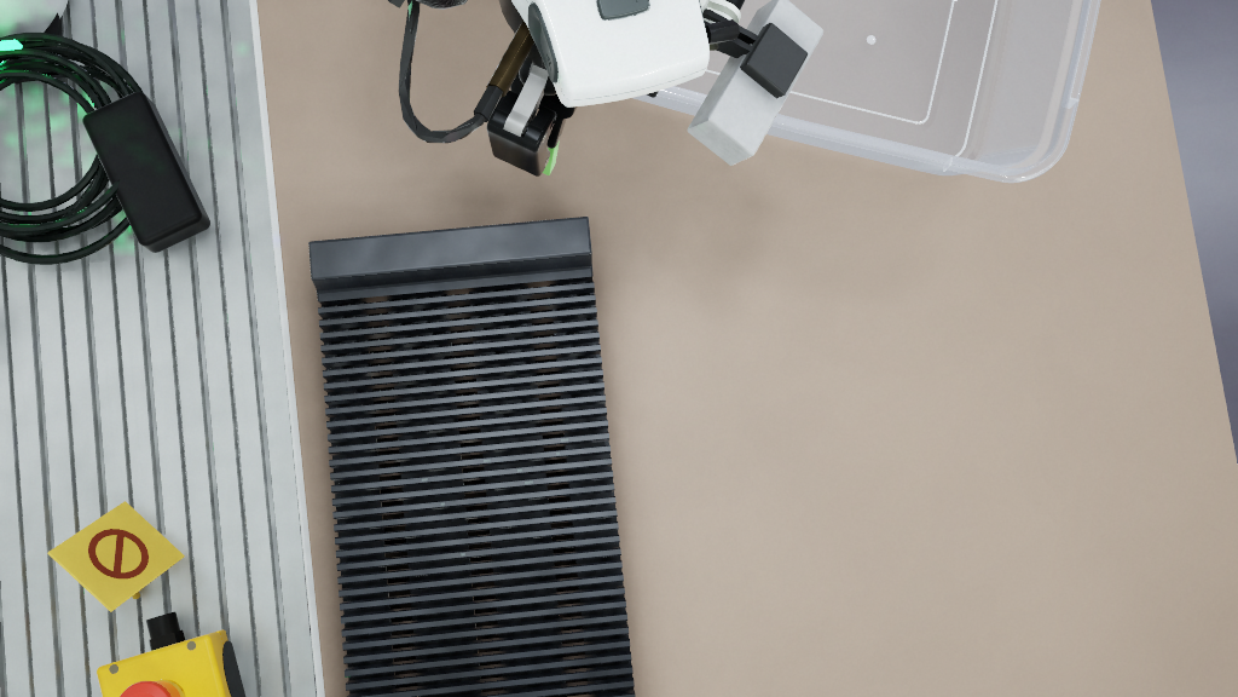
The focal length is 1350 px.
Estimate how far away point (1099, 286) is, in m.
0.91
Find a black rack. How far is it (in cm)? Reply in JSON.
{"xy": [421, 293], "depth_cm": 86.6}
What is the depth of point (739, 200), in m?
0.91
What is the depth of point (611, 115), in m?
0.91
